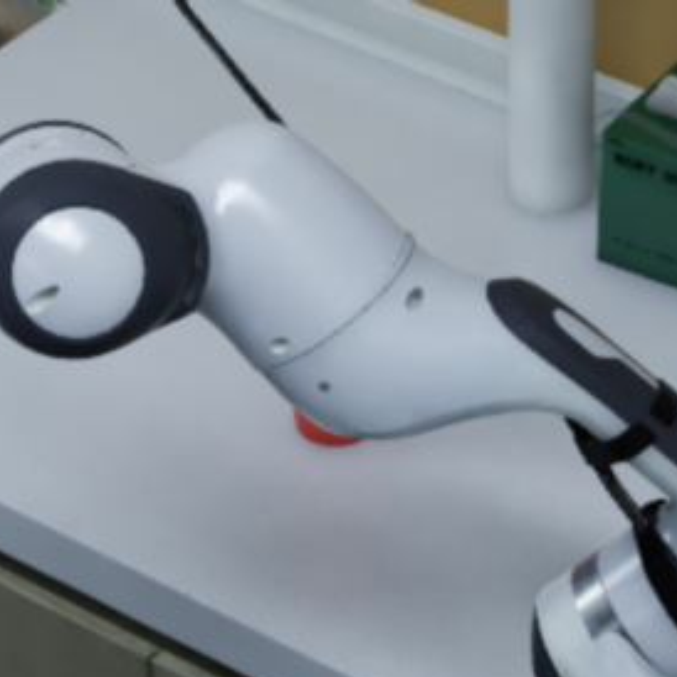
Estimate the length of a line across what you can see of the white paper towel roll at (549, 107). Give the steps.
Actual size ≈ 6.2 cm
Edge pixels: (509, 107), (594, 107)
Size in the image = 594 - 509 = 85 px
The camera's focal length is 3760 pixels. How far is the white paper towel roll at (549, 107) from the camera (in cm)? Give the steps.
Distance = focal length · actual size / size in the image = 3760 · 6.2 / 85 = 274.3 cm
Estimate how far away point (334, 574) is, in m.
2.51
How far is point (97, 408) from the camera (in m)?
2.65
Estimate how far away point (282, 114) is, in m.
2.92
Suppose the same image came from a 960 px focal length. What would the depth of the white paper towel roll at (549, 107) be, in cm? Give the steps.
Distance = focal length · actual size / size in the image = 960 · 6.2 / 85 = 70.0 cm
